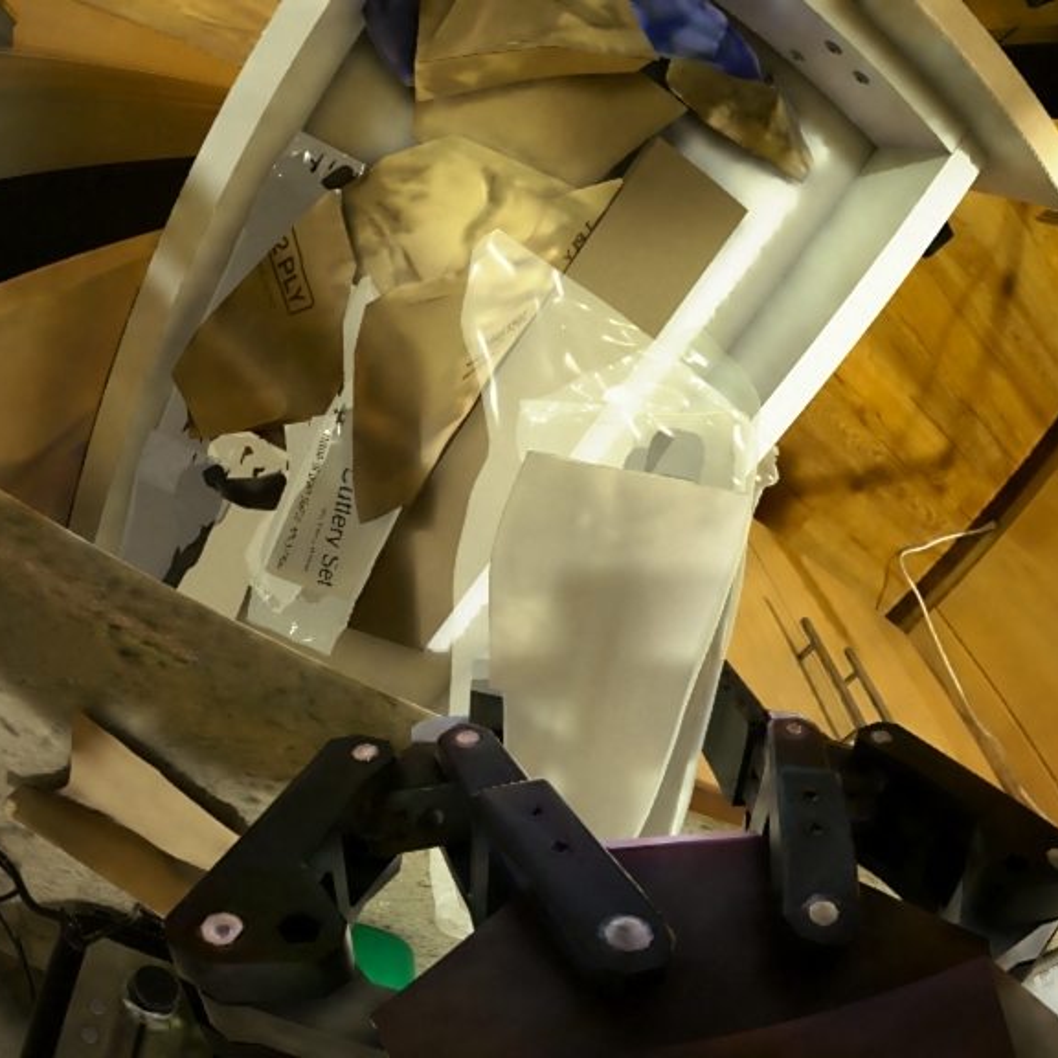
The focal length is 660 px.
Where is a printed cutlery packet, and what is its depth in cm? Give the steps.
Location: (320, 597)
Endpoints: (288, 496), (385, 541)
Size in the image = √((385 - 288)² + (541 - 496)²) = 107 px
Real size ≈ 5.0 cm
Depth = focal length · real size / size in the image = 660 · 5.0 / 107 = 30.8 cm
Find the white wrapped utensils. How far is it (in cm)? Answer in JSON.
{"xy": [618, 480], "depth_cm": 11.4}
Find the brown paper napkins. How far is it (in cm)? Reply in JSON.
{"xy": [125, 840], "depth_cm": 25.0}
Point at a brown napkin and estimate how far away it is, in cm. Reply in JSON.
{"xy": [292, 342], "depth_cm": 26.1}
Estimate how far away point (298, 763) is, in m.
0.235
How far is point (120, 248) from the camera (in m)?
0.262
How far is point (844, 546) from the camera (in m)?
1.200
